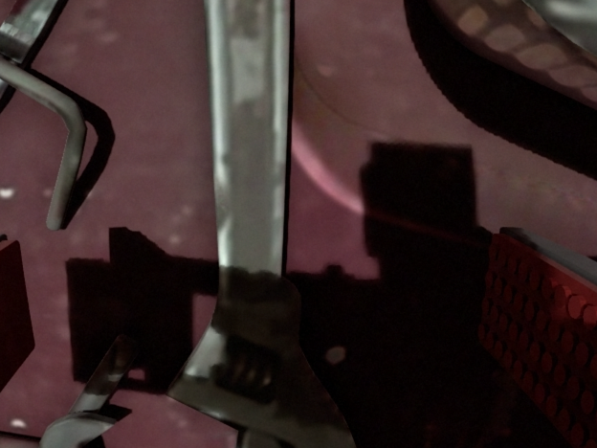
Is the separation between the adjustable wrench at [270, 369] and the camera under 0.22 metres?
Yes.
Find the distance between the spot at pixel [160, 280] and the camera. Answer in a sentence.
Its depth is about 0.140 metres.
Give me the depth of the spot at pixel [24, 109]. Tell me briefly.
Somewhere near 0.132 metres.
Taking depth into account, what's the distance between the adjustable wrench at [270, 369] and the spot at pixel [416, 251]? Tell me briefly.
Straight line: 0.052 metres.
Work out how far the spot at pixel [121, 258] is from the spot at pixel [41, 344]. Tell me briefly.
Around 0.035 metres, point to point.
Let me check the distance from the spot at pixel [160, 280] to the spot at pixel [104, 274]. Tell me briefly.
0.016 metres or so.
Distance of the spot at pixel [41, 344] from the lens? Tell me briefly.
About 0.137 metres.
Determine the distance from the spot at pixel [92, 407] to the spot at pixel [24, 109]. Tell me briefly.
0.085 metres
